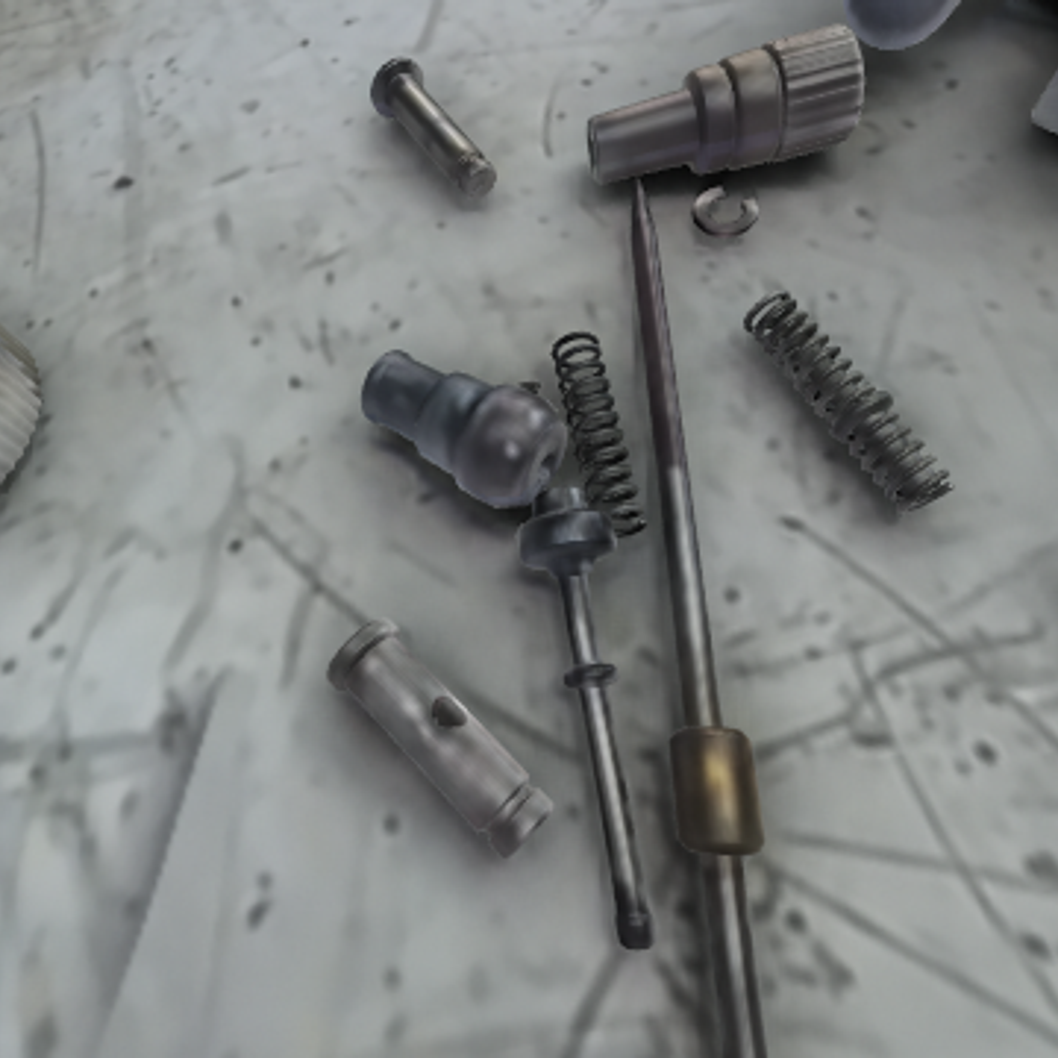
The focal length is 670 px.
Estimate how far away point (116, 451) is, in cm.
9.1
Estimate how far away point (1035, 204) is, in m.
0.086
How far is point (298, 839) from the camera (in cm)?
6.9
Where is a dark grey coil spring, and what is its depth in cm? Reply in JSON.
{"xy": [618, 498], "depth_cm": 7.7}
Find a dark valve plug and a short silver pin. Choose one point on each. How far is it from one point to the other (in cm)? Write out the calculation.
Dark valve plug: at (474, 421), depth ≈ 7.0 cm
Short silver pin: at (380, 680), depth ≈ 6.6 cm
Gap in the image plane ≈ 2.8 cm
Depth gap = 7.0 − 6.6 = 0.4 cm
Straight-line distance = √(gap in the image plane² + depth gap²) = √(2.8² + 0.4²) = 2.8 cm
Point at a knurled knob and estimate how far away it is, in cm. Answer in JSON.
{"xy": [753, 121], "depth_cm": 8.4}
